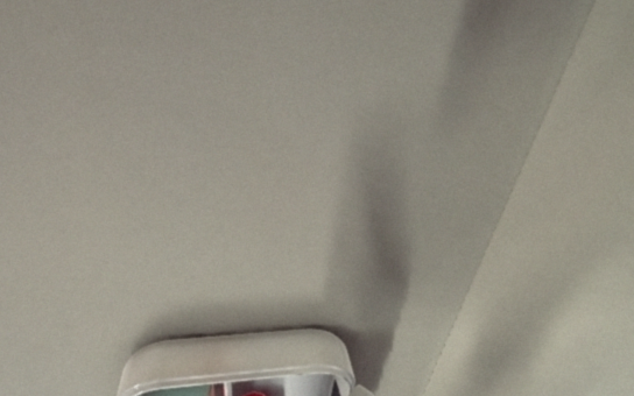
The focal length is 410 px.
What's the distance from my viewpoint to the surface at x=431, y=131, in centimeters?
11.6 centimeters
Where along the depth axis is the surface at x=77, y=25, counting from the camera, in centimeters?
8.5 centimeters
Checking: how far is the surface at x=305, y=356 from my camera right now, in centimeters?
14.9 centimeters
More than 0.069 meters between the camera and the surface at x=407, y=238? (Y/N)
Y
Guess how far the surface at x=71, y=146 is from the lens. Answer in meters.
0.101 meters
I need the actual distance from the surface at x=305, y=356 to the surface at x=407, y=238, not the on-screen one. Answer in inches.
2.2 inches
